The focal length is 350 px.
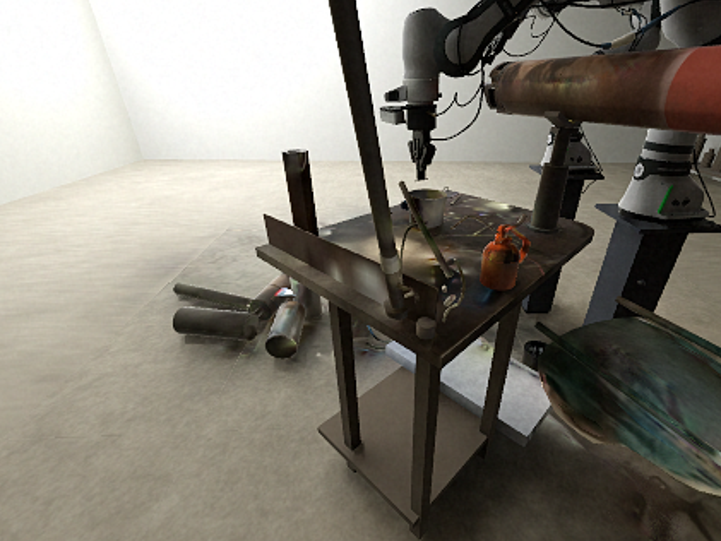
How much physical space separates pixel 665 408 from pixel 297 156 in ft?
2.783

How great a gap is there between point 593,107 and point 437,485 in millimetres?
988

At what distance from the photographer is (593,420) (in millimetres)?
566

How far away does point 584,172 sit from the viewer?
1401 mm

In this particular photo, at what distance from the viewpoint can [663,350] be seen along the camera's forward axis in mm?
647

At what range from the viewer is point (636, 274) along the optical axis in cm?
95.0

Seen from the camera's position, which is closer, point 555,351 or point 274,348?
point 555,351

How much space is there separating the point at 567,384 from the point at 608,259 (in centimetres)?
63.5

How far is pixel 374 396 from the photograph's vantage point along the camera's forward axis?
120.8 centimetres

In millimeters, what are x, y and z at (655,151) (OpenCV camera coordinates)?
(767, -303, 828)

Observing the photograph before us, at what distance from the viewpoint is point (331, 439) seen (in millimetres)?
1072

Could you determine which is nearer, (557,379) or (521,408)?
(557,379)

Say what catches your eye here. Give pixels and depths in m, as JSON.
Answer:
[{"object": "stout pipe", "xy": [185, 324], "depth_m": 1.717}, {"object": "post", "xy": [382, 221], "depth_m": 0.472}, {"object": "upright rusty pipe", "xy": [302, 165], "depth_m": 0.782}, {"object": "shiny metal cylinder", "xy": [290, 336], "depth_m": 1.538}]

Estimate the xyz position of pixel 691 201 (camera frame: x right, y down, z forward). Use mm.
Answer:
(897, -183, 843)

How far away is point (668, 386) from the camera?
22.34 inches

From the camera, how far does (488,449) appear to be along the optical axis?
105.8cm

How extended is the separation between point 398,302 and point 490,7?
0.595 metres
